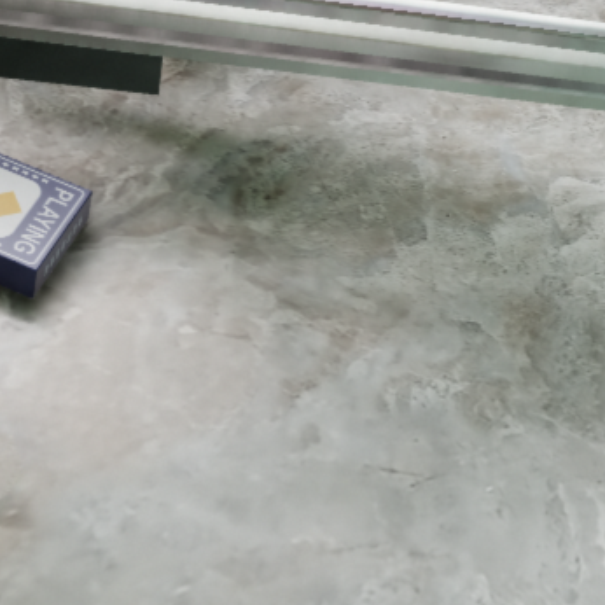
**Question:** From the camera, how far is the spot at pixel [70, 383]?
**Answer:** 90.1 centimetres

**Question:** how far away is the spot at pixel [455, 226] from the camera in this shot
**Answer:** 101.5 centimetres

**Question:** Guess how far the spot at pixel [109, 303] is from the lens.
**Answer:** 93.8 centimetres

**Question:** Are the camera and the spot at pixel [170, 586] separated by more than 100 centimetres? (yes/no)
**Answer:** No

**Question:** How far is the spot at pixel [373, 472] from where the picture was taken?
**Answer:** 89.9 centimetres

